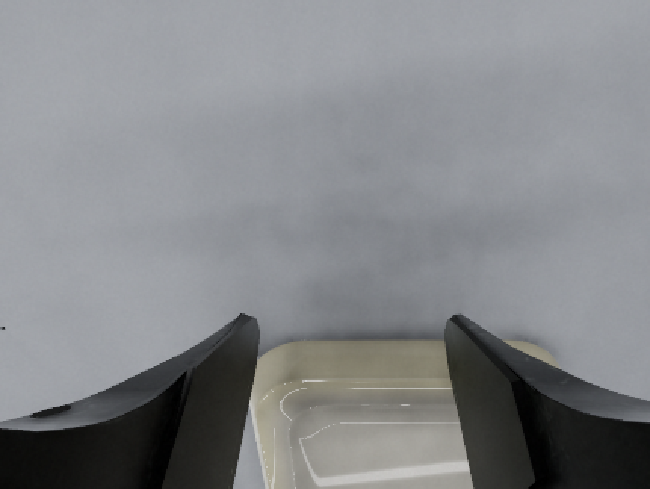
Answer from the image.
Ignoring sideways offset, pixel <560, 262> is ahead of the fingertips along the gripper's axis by 1.1 in.
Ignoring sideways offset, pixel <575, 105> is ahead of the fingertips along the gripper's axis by 2.0 in.
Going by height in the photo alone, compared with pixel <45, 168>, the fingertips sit lower.
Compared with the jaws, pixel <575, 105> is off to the right.
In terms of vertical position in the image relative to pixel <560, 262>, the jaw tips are further down.
